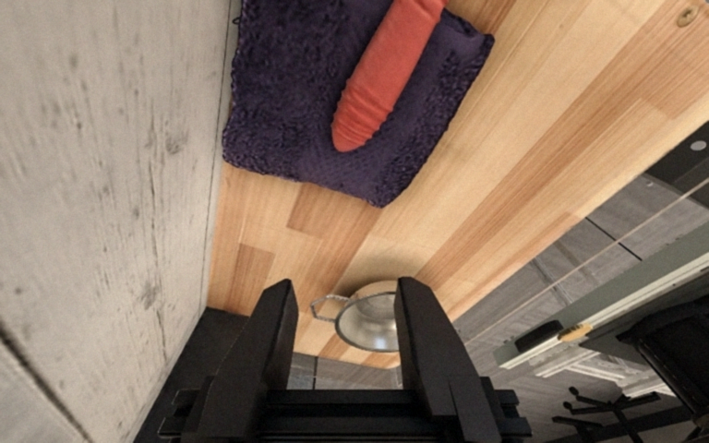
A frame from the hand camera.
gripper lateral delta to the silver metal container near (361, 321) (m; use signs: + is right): 0.010
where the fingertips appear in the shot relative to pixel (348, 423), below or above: above
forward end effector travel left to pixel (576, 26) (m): 0.082
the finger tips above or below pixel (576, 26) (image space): below
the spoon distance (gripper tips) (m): 0.094
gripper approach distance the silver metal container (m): 0.072
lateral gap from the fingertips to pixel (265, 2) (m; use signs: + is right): -0.034
